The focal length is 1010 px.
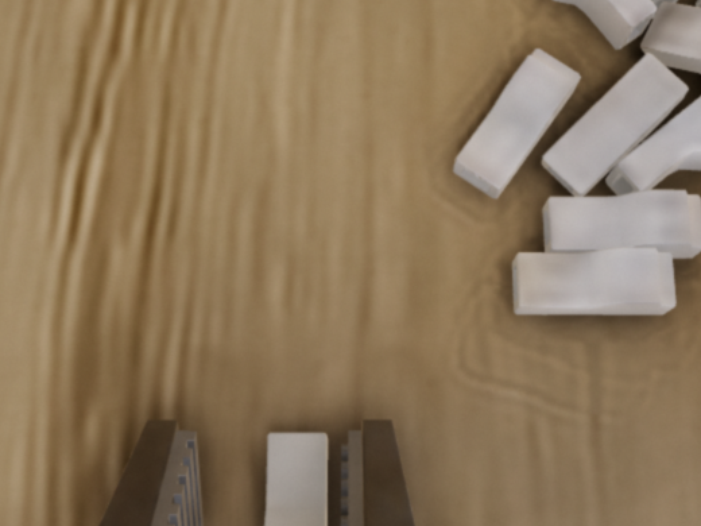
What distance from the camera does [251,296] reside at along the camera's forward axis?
0.596ft

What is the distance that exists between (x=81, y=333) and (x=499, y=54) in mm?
93

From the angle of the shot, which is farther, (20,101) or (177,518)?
(20,101)

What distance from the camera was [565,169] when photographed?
7.07 inches

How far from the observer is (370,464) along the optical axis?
144 millimetres

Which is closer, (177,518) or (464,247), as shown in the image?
(177,518)

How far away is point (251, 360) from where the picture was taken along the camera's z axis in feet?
0.587

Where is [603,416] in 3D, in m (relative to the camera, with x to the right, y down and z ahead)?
(0.044, 0.027, 0.176)

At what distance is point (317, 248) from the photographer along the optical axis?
18.4 centimetres

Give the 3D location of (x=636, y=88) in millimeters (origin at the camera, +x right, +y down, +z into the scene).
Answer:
(51, -31, 179)

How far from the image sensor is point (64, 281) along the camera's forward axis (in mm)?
183

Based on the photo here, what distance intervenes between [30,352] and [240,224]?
0.044 m

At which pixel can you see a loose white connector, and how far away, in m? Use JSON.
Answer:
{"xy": [574, 157], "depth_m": 0.179}

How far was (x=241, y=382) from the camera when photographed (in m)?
0.178

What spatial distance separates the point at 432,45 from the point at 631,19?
0.121ft

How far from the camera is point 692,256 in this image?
0.181m

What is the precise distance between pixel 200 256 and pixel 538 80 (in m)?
0.069

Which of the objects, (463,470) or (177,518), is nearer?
(177,518)
